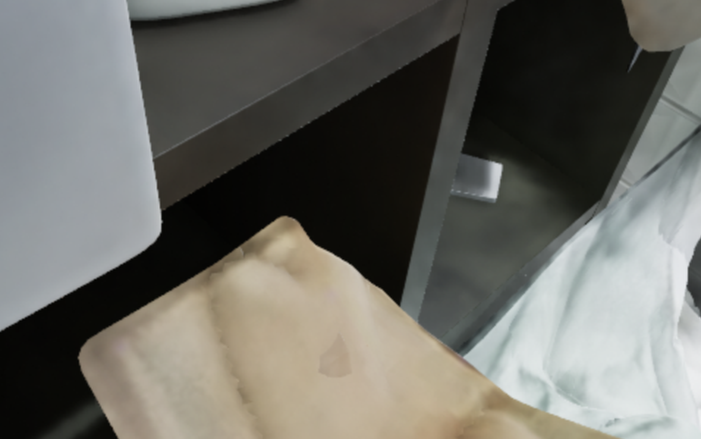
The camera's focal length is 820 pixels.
Depth difference? pixel (550, 338) vs. pixel (448, 422). Answer in a sentence.
Answer: That's about 0.187 meters.
How far is pixel (144, 121) from me, looking through this camera? Tell me briefly.
Answer: About 0.148 meters.
Pixel (668, 405) — depth? Answer in a sentence.
Answer: That's 0.522 meters.
Distance of pixel (450, 410) from camera < 0.4 meters?
Answer: yes
For pixel (176, 47) and pixel (52, 404), which is farther from the camera? Answer in a sentence.
Answer: That's pixel (52, 404).
What's the spatial distance between pixel (52, 404) and pixel (550, 338)? Tell me briefly.
Answer: Around 0.280 meters.
